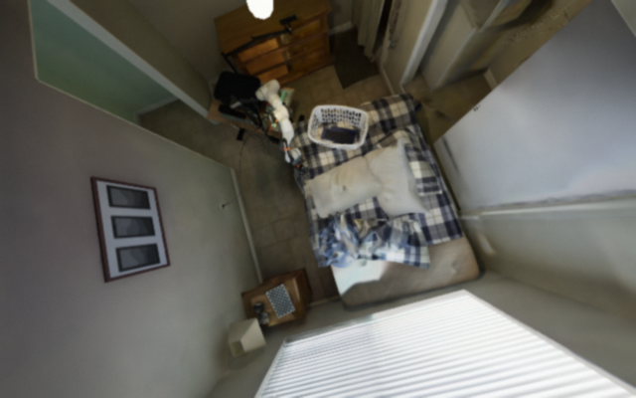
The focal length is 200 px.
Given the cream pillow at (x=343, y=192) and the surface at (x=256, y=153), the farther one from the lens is the surface at (x=256, y=153).
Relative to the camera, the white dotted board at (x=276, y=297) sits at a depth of 213 cm.
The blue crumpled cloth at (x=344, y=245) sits 204 cm from the camera.
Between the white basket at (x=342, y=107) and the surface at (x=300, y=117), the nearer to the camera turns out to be the white basket at (x=342, y=107).
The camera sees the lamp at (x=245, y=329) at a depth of 176 cm.
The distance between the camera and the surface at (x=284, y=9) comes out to 231 cm.
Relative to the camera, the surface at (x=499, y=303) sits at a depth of 147 cm.
